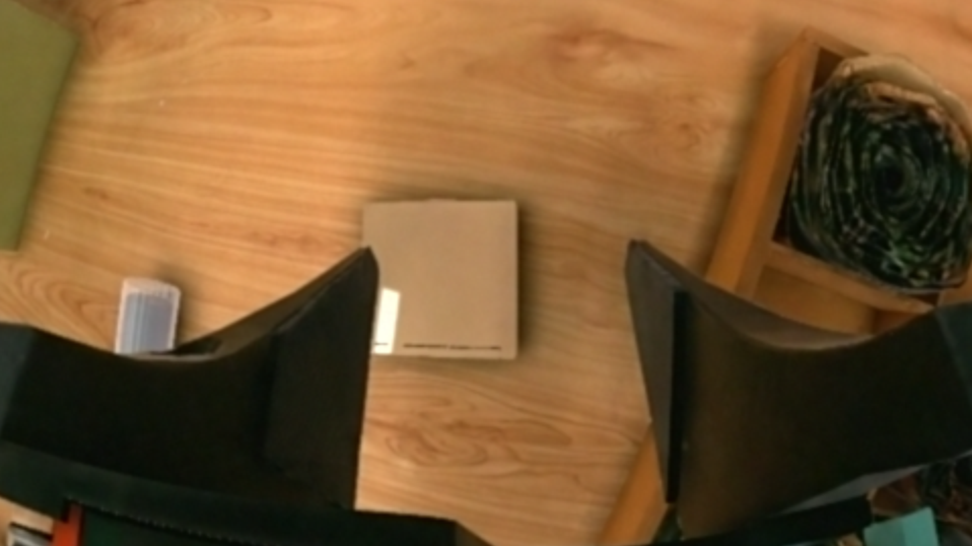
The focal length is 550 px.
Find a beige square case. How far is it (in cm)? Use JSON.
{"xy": [451, 295], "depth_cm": 22.6}
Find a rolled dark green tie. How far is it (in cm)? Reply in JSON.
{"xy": [891, 122], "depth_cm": 17.5}
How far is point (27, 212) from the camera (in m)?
0.261
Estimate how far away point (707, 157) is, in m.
0.237
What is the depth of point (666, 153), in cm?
23.8
